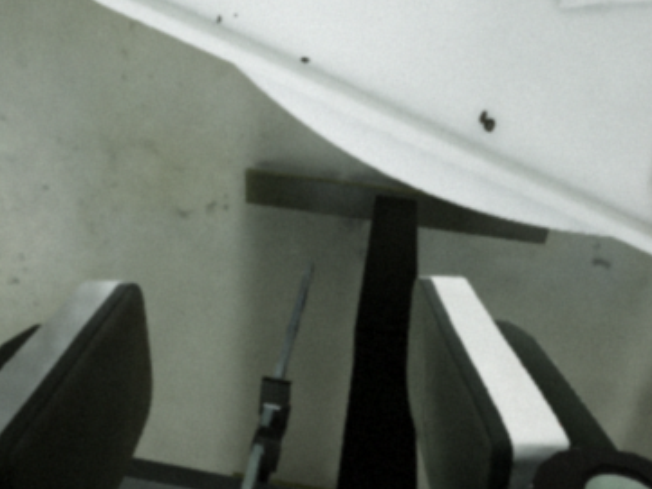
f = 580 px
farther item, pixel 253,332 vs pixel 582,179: pixel 253,332
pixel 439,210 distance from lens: 115.6cm
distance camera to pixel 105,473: 6.7cm
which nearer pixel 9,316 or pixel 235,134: pixel 235,134
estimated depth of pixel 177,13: 41.0cm
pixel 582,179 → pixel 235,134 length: 88.5cm
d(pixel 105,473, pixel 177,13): 40.0cm
